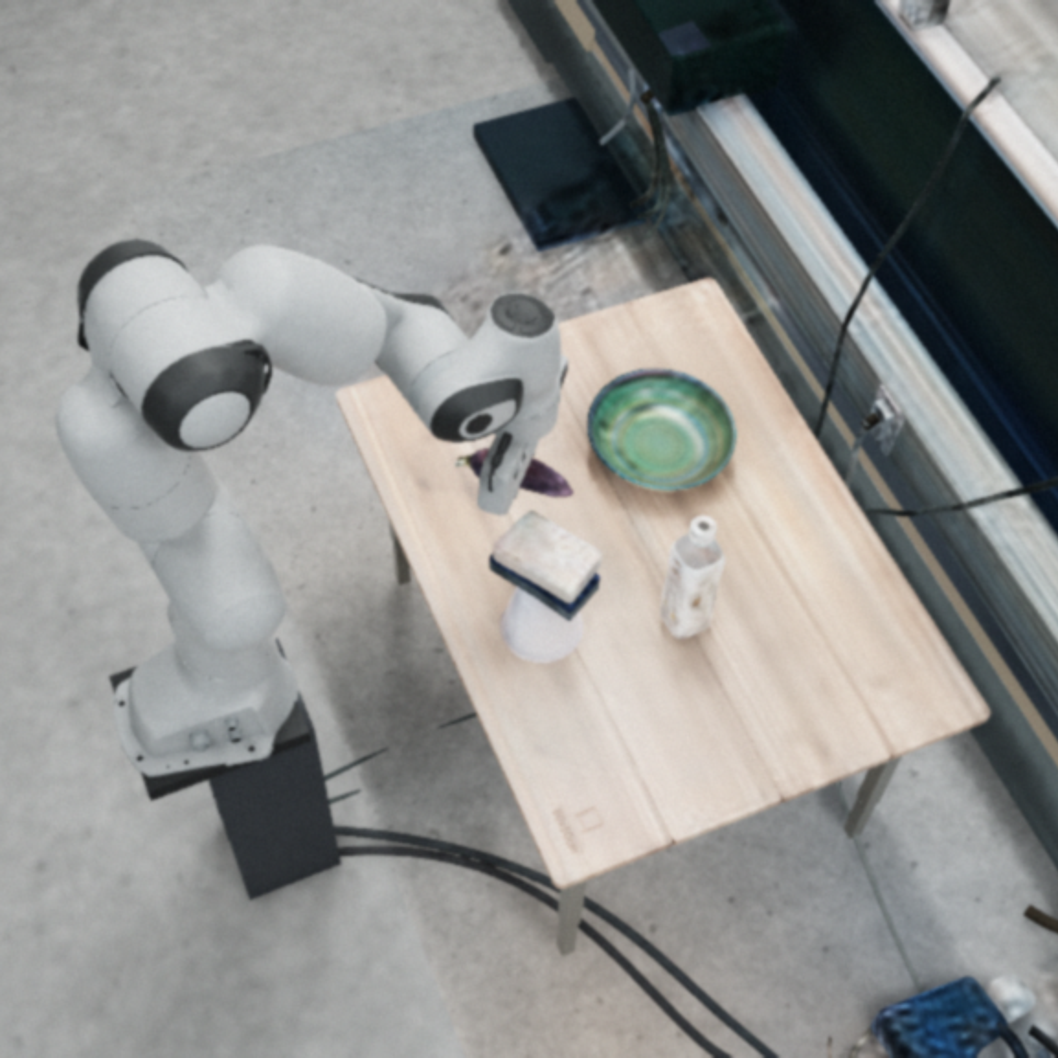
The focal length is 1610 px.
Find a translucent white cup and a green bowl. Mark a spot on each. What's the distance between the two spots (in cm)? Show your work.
Translucent white cup: at (555, 638), depth ≈ 202.6 cm
Green bowl: at (684, 450), depth ≈ 223.3 cm
Difference in the image plane ≈ 30.5 cm
Depth difference = 223.3 - 202.6 = 20.7 cm
Straight-line distance = √(difference in the image plane² + depth difference²) = √(30.5² + 20.7²) = 36.9 cm
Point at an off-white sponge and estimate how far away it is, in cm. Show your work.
Location: (520, 548)
Edges: (507, 530), (589, 581)
Span in the image = √((589 - 507)² + (581 - 530)²) = 97 px
Real span ≈ 11.8 cm
Depth = focal length · real span / span in the image = 1610 · 11.8 / 97 = 195.9 cm
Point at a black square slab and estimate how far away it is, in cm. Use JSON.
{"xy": [535, 175], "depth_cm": 311.2}
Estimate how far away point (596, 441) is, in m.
2.200
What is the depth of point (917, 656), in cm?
207.3
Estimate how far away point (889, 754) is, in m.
1.995
